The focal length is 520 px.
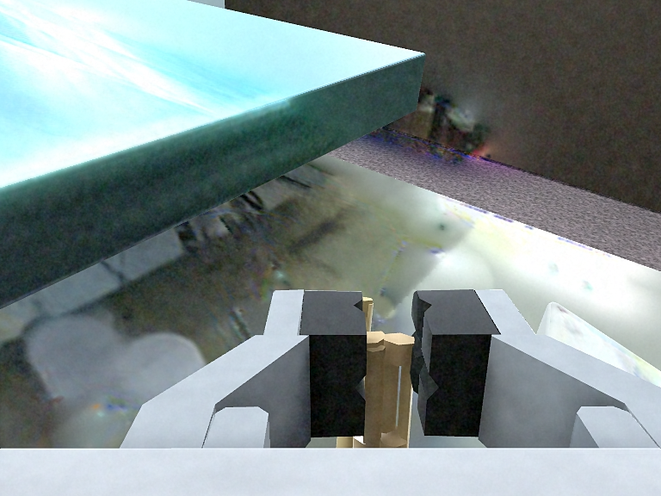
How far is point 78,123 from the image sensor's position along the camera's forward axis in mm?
387

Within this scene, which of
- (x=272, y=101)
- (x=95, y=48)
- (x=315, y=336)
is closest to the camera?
(x=315, y=336)

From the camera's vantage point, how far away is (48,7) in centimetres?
74.5

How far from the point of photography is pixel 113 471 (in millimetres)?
37

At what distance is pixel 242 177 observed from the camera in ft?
1.546

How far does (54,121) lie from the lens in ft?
1.267

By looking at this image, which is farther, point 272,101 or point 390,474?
point 272,101

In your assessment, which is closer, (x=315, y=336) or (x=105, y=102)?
(x=315, y=336)

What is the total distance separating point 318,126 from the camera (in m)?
0.542

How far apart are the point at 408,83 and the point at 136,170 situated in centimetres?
42.4

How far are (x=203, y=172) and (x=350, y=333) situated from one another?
0.378m

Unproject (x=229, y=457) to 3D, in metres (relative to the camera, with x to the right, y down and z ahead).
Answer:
(-0.008, 0.016, 0.039)

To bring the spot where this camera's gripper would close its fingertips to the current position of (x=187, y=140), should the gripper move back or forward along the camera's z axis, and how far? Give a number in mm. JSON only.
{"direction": "forward", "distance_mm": 307}

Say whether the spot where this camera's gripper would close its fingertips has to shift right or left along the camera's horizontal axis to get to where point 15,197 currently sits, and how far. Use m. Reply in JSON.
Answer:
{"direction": "left", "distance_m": 0.194}

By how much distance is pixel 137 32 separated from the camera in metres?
0.658

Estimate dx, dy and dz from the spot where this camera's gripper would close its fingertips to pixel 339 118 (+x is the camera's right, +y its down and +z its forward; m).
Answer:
(0.000, -0.156, 0.479)

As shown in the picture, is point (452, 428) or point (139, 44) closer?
point (452, 428)

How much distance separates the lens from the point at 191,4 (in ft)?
2.823

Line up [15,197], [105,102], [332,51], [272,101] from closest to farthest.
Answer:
[15,197]
[105,102]
[272,101]
[332,51]

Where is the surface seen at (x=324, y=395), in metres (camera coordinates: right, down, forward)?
(-0.001, 0.021, 0.076)

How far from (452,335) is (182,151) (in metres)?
0.363

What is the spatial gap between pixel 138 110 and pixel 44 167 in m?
0.120

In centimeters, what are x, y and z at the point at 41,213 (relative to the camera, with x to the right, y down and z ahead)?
(-17.9, -2.2, 32.2)

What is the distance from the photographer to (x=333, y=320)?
0.249 feet

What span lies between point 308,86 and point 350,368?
1.573 feet

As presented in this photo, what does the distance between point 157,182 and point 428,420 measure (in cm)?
35.3

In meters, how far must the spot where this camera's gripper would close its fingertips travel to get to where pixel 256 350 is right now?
0.032
